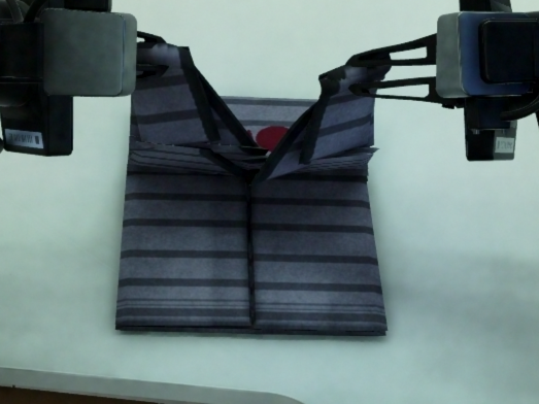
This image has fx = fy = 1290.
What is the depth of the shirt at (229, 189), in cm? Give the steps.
Real span: about 16.6 cm
Endpoints: (125, 186), (367, 193)
Apparent span = sqrt((367 - 125)^2 + (193 - 186)^2) = 242 px
Depth = focal length * real span / apparent span = 1290 * 16.6 / 242 = 88.5 cm
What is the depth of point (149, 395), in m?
0.771
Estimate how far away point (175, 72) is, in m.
0.772
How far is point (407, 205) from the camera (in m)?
0.902
